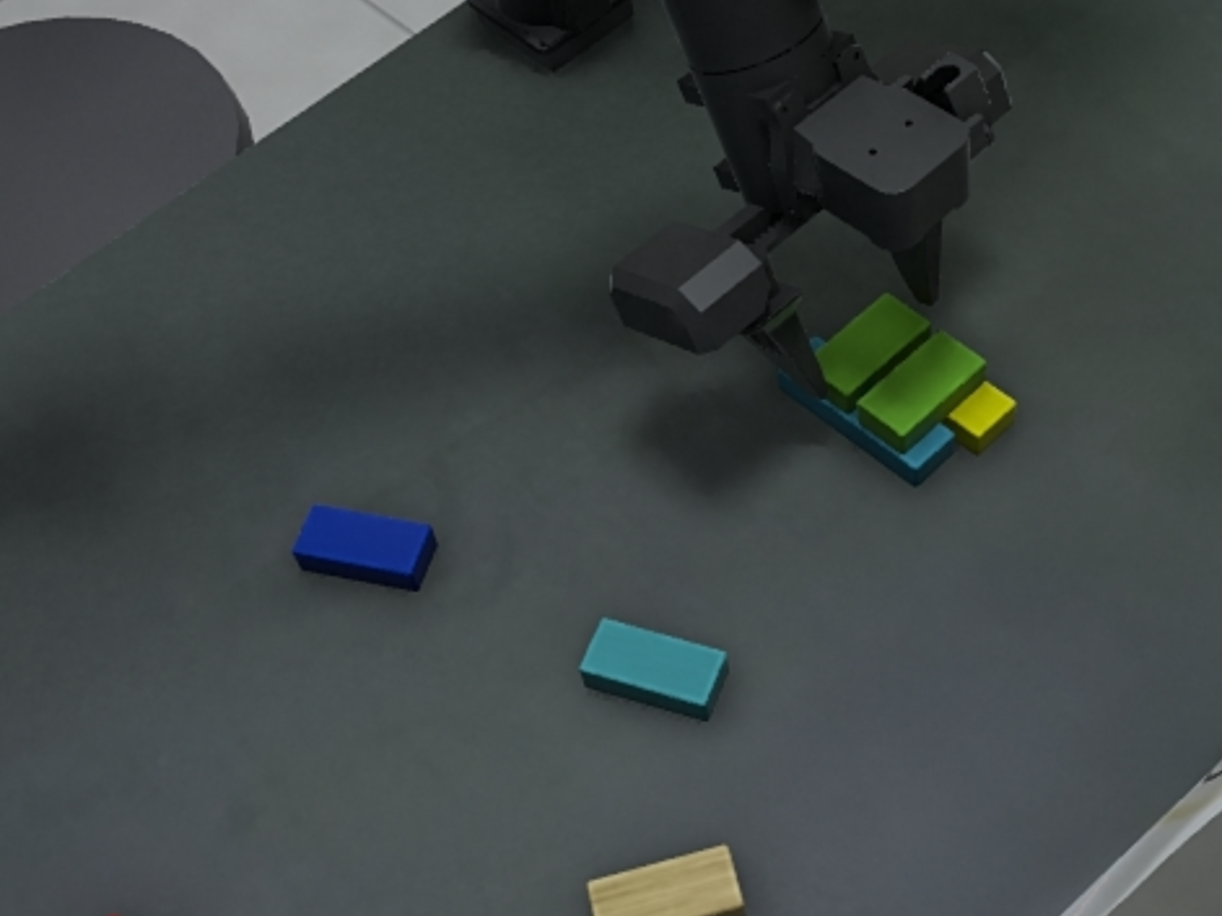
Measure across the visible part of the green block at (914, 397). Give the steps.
Physical size ≈ 5.6 cm
Opposite edges: (874, 434), (967, 350)
Size in pixels = √((967 - 874)² + (434 - 350)²) = 125 px
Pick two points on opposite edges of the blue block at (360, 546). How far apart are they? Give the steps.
Physical size ≈ 5.9 cm
Opposite edges: (298, 534), (432, 560)
Size in pixels = √((432 - 298)² + (560 - 534)²) = 136 px
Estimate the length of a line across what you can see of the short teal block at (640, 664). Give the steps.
Physical size ≈ 5.8 cm
Opposite edges: (586, 649), (721, 688)
Size in pixels = √((721 - 586)² + (688 - 649)²) = 141 px
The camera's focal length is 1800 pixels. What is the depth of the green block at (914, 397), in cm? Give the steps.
Distance from the camera = focal length · physical size / size in pixels = 1800 · 5.6 / 125 = 80.6 cm
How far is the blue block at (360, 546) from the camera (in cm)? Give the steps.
Distance from the camera = focal length · physical size / size in pixels = 1800 · 5.9 / 136 = 78.1 cm
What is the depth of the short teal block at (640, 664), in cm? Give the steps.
Distance from the camera = focal length · physical size / size in pixels = 1800 · 5.8 / 141 = 74.0 cm
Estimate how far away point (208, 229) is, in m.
0.90
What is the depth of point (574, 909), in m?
0.69
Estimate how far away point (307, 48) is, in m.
2.06
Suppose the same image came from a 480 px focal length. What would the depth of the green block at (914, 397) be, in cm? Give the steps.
Distance from the camera = focal length · physical size / size in pixels = 480 · 5.6 / 125 = 21.5 cm
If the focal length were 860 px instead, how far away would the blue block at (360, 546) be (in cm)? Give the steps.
Distance from the camera = focal length · physical size / size in pixels = 860 · 5.9 / 136 = 37.3 cm
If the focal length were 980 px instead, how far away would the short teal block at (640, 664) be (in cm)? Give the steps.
Distance from the camera = focal length · physical size / size in pixels = 980 · 5.8 / 141 = 40.3 cm
